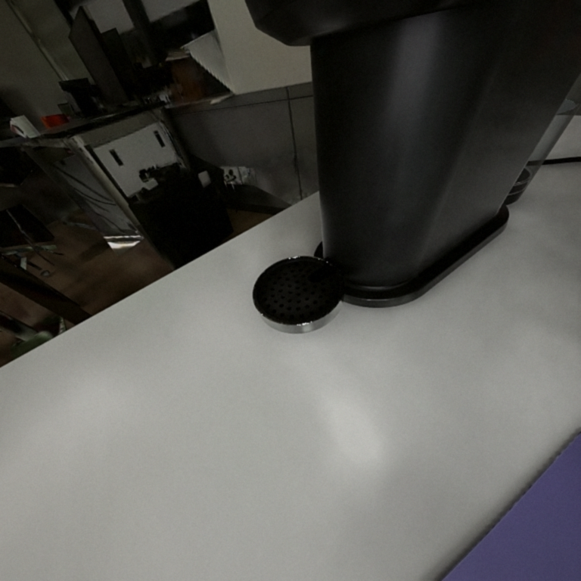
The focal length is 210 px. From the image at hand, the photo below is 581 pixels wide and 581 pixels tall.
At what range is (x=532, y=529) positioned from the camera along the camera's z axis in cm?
11.1

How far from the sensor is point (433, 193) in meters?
0.146

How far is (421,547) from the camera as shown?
0.114 metres

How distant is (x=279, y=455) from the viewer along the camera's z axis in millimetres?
151

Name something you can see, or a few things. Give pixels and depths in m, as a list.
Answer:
- small round cup stand [284,294]: 0.206 m

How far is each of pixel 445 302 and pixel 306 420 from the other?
6.80 inches

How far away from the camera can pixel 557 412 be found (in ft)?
0.463

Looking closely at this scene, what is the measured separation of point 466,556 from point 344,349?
0.414 ft

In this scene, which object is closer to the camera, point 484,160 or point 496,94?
point 496,94

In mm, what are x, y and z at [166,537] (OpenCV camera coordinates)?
(-78, 156, 133)

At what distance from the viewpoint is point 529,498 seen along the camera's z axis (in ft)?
0.386

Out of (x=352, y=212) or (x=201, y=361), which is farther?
(x=201, y=361)

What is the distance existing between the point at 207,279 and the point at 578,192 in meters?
0.515

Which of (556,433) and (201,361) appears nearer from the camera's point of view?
(556,433)

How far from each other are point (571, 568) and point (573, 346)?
13.9cm

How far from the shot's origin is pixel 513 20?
0.311 feet

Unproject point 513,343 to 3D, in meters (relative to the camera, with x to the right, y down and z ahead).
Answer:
(0.184, 0.043, 0.174)

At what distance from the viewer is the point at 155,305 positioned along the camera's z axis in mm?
275
